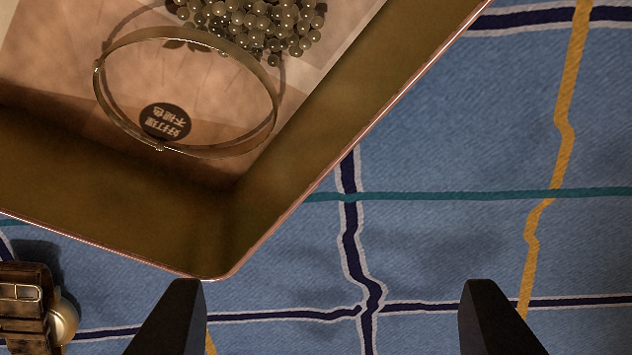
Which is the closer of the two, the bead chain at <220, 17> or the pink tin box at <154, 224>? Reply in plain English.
Comparing the bead chain at <220, 17> and the pink tin box at <154, 224>, the smaller distance from the camera belongs to the bead chain.
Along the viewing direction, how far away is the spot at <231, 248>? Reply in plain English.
The depth of the spot at <231, 248> is 25.0 cm.
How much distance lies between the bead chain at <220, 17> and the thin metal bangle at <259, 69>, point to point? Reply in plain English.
A straight line from the bead chain at <220, 17> to the thin metal bangle at <259, 69> would be 2.1 cm long.
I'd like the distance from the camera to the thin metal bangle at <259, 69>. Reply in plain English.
In camera coordinates, the thin metal bangle at <259, 69> has a depth of 21.5 cm.
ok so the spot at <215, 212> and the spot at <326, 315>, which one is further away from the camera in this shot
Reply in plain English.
Of the spot at <215, 212> and the spot at <326, 315>, the camera is farther from the spot at <326, 315>.
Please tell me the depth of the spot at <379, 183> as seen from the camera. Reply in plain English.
The spot at <379, 183> is at a depth of 27.4 cm.
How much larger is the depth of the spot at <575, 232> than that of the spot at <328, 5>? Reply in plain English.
Measured from the camera, the spot at <575, 232> sits behind the spot at <328, 5> by 7.1 cm.
